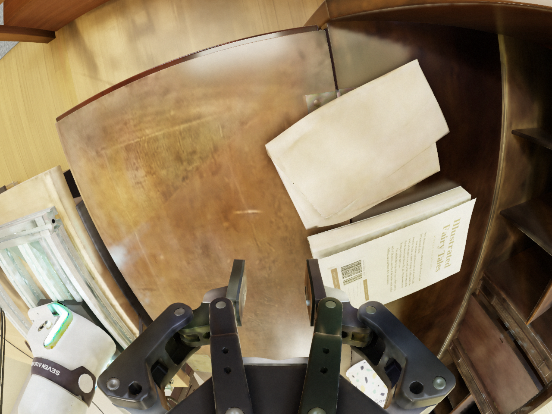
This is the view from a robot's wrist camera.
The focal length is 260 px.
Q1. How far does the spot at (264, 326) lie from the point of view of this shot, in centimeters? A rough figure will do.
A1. Its depth is about 36 centimeters.

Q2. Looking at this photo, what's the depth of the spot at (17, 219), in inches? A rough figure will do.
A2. The camera is 12 inches from the spot at (17, 219).

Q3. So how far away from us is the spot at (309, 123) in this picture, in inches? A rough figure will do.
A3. Somewhere near 9 inches.

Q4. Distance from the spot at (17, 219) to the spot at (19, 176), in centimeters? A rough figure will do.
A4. Just about 124 centimeters.

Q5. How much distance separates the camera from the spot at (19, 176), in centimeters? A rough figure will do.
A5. I'd say 96 centimeters.

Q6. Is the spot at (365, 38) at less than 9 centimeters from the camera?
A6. no

